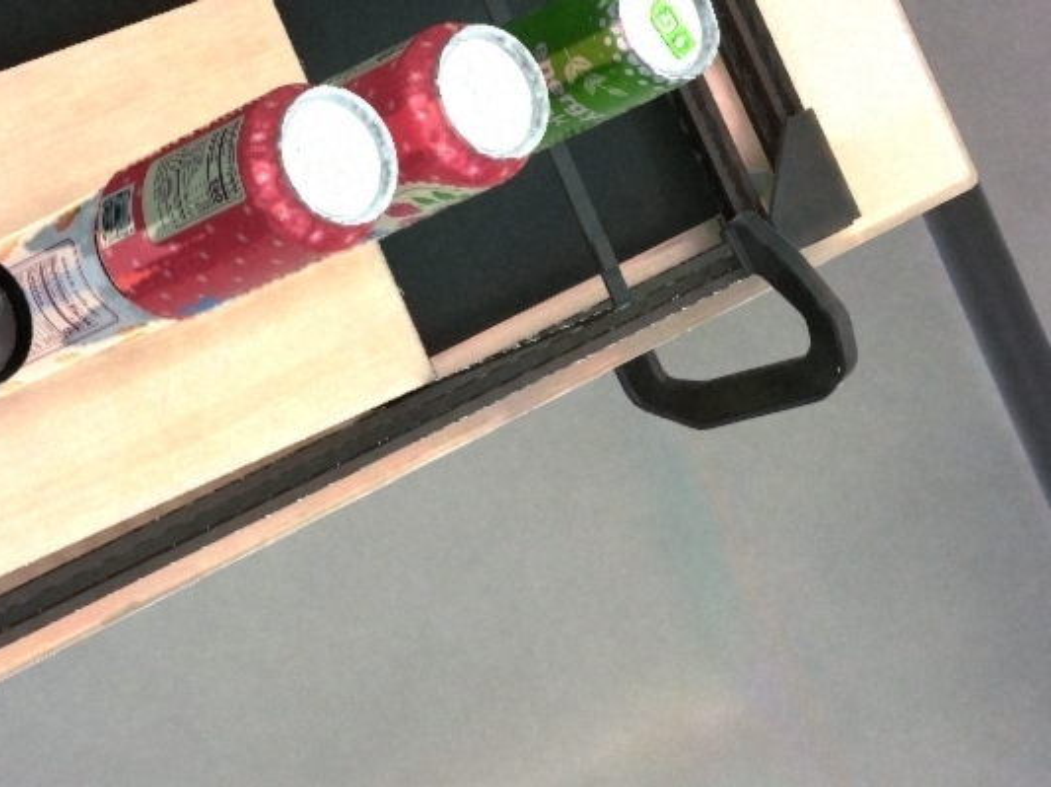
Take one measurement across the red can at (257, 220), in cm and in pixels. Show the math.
Physical size ~ 6.6 cm
Edge pixels: (208, 122), (285, 277)
Size in the image = sqrt((285 - 208)**2 + (277 - 122)**2) = 173 px
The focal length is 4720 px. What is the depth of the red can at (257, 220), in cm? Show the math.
Depth = focal length * physical size / size in the image = 4720 * 6.6 / 173 = 180.1 cm
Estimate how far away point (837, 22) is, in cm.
241.0
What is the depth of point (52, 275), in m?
1.853
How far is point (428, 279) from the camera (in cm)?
219.5
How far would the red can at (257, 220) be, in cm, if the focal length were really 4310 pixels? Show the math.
Depth = focal length * physical size / size in the image = 4310 * 6.6 / 173 = 164.4 cm
